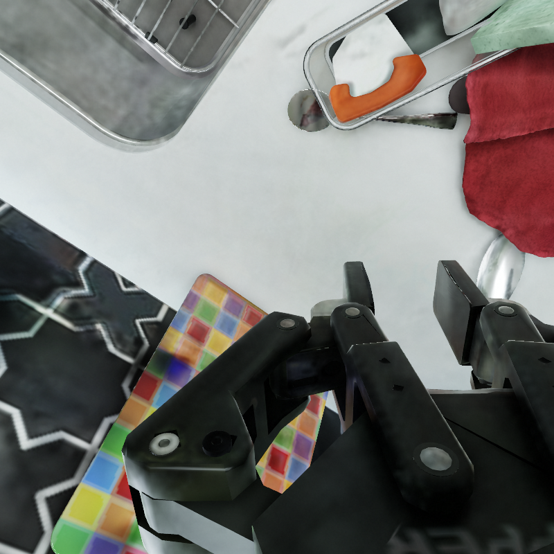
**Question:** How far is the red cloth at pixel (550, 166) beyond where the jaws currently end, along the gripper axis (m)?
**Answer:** 0.249

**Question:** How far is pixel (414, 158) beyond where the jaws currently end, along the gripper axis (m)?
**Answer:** 0.298

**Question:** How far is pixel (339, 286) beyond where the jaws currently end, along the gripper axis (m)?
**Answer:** 0.338

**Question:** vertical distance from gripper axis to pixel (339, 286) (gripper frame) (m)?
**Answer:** down 0.164

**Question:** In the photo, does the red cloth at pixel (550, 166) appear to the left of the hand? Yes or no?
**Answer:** No

